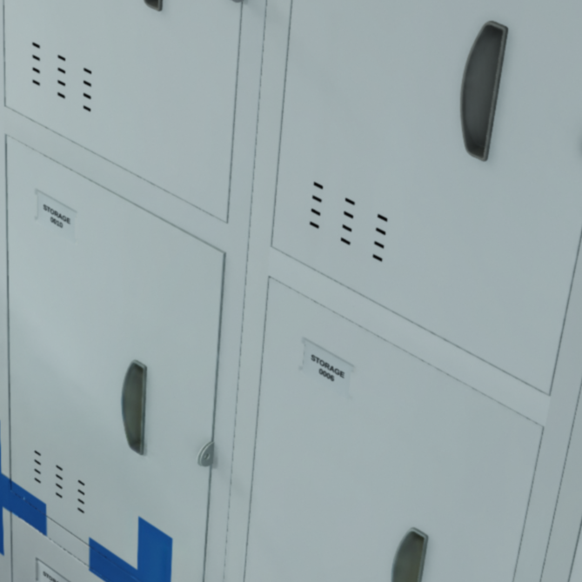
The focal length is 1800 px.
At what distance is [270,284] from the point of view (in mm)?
1600

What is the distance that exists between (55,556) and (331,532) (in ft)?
1.521

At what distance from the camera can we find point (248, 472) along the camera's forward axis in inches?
67.83

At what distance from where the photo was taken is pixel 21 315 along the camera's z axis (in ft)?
6.163

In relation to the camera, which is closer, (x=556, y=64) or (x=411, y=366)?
(x=556, y=64)

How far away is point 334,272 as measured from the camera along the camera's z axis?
1.538 m

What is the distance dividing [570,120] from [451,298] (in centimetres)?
20.8

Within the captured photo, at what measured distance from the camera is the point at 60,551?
2005 mm

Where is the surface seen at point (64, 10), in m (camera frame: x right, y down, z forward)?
(-0.206, -0.255, 1.646)

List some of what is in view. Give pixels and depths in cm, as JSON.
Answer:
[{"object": "locker door", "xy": [161, 26], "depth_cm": 156.8}]

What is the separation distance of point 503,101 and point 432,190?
11.2 cm

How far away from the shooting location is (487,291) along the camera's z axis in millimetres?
1428

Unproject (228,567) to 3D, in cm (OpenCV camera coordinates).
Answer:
(-6.3, 27.8, 180.3)

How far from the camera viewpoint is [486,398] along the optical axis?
1.473m

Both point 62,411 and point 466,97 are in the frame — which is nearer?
point 466,97

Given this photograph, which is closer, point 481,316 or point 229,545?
point 481,316

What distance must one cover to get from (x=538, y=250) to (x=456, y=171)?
0.090 meters

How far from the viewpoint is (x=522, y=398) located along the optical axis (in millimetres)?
1445
